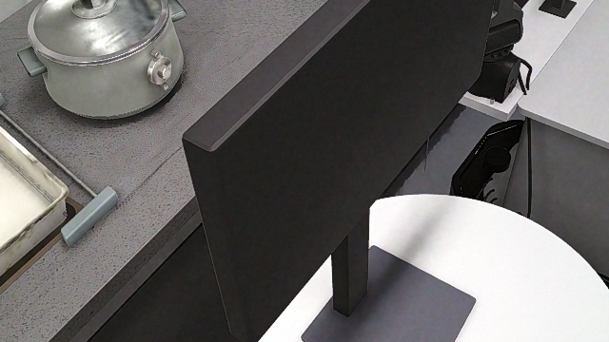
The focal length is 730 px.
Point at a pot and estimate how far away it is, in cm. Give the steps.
Position in the image: (119, 85)
Endpoints: (45, 83), (180, 46)
Size in pixels = sqrt((180 - 45)^2 + (83 - 46)^2) = 140 px
Actual size: about 23.6 cm
Distance from the camera = focal length * actual size / size in pixels = 730 * 23.6 / 140 = 123.1 cm
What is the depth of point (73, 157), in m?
1.226
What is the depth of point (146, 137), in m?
1.245
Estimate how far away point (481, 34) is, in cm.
97.9
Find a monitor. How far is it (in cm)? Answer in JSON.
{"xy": [333, 142], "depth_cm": 74.3}
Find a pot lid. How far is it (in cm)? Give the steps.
Position in the image: (114, 20)
Endpoints: (28, 20), (165, 20)
Size in pixels = 165 - 28 = 137 px
Actual size: about 23.1 cm
Distance from the camera = focal length * actual size / size in pixels = 730 * 23.1 / 137 = 123.1 cm
